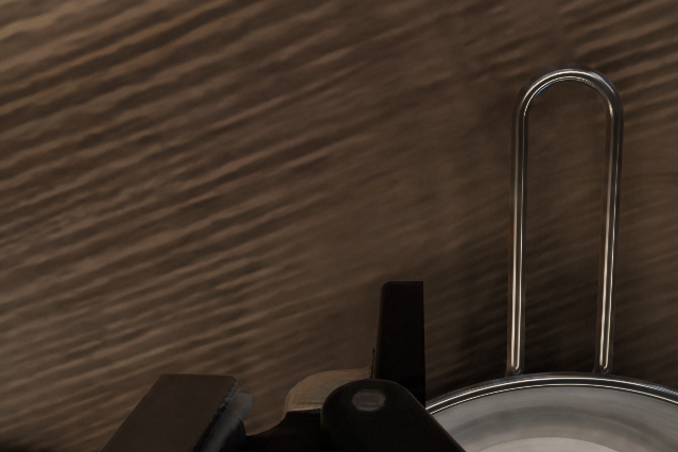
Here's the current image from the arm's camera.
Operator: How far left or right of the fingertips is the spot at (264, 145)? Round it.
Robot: The lateral move that lines the hand up with the spot at (264, 145) is 6 cm left.
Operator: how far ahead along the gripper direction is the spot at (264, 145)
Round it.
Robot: To be level with the spot at (264, 145), the gripper must still advance 6 cm.
